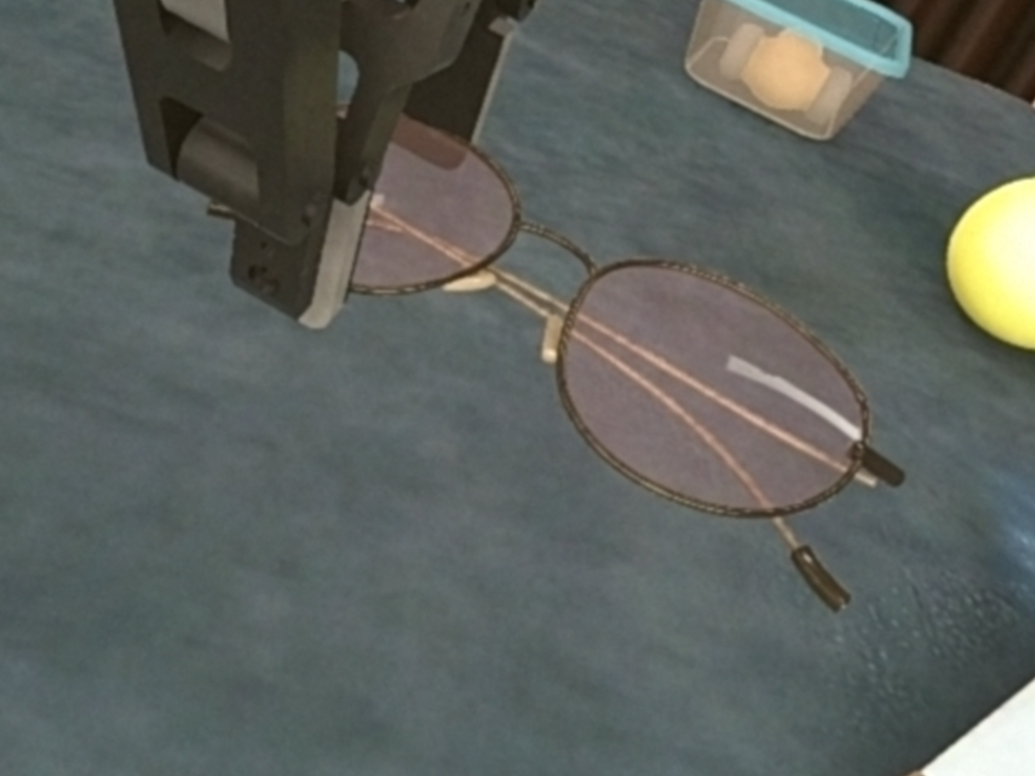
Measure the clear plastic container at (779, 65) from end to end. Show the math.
True size ≈ 10.0 cm
Edge pixels: (693, 31), (857, 110)
Size in the image = sqrt((857 - 693)^2 + (110 - 31)^2) = 182 px
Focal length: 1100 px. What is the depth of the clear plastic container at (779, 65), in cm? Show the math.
Depth = focal length * true size / size in the image = 1100 * 10.0 / 182 = 60.4 cm
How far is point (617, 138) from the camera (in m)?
0.510
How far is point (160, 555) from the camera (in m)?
0.220
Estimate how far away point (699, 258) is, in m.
0.432
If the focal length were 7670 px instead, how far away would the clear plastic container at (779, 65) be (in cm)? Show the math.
Depth = focal length * true size / size in the image = 7670 * 10.0 / 182 = 421.4 cm
